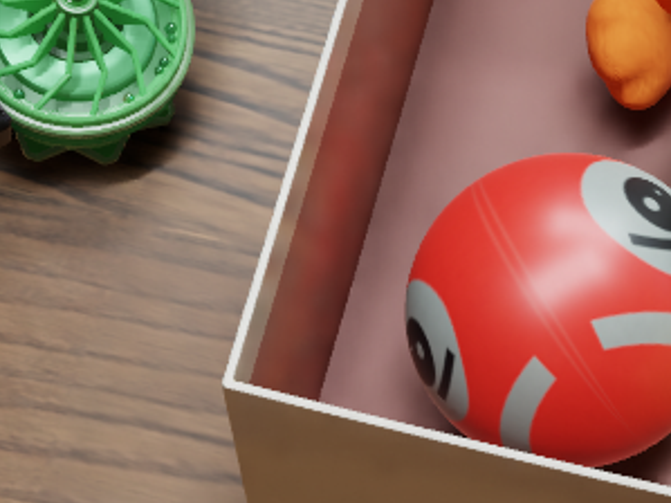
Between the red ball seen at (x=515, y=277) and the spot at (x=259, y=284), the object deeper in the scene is the red ball seen at (x=515, y=277).
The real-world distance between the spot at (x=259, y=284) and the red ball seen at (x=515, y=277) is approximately 5.8 centimetres.
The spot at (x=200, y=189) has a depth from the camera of 34.0 centimetres.
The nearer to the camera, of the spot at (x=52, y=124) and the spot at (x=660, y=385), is the spot at (x=660, y=385).
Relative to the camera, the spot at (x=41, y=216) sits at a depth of 33.7 centimetres.
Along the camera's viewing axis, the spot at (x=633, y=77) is 31.9 centimetres out.
